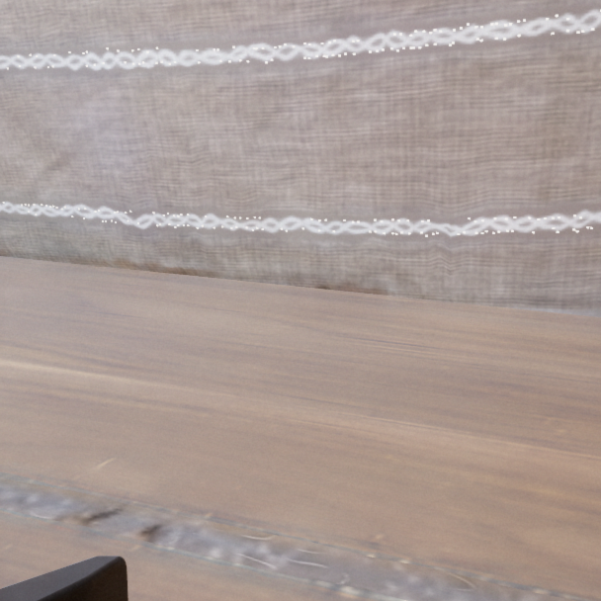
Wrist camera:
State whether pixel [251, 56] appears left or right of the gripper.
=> left
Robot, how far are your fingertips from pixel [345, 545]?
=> roughly 138 mm
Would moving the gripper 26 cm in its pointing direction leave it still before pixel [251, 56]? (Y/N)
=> Y
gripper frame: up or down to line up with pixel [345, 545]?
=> down
